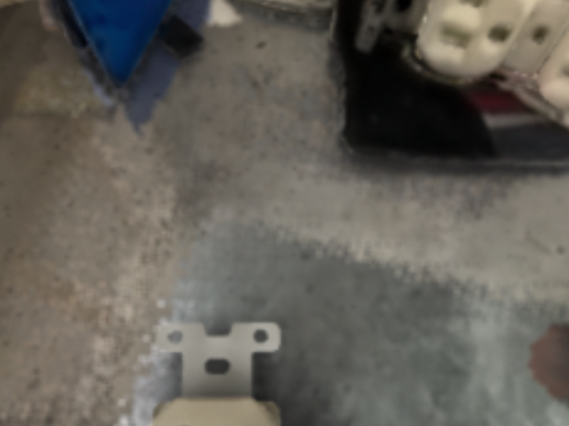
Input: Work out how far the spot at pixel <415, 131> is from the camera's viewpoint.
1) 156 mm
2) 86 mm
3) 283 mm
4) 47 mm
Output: 1
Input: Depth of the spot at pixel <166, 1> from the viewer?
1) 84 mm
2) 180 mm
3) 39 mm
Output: 2
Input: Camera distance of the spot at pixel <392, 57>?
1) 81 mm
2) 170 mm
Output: 2
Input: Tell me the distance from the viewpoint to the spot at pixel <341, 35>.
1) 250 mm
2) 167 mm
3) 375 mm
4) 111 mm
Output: 2
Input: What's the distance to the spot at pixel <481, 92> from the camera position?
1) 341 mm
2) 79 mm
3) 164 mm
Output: 3
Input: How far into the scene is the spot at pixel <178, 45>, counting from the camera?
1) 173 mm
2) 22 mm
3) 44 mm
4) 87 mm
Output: 1
